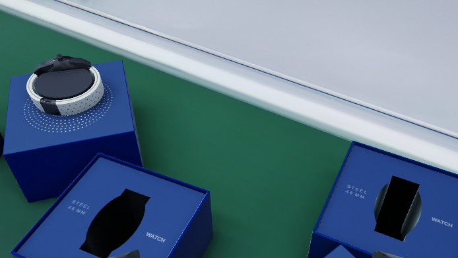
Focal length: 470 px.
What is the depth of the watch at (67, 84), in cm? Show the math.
True size ≈ 7.1 cm
Edge pixels: (33, 102), (96, 69)
Size in the image = √((96 - 33)² + (102 - 69)²) = 71 px
Distance from the camera = focal length × true size / size in the image = 470 × 7.1 / 71 = 47.0 cm
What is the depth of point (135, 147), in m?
0.49
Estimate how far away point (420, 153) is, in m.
0.56
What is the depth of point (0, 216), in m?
0.49
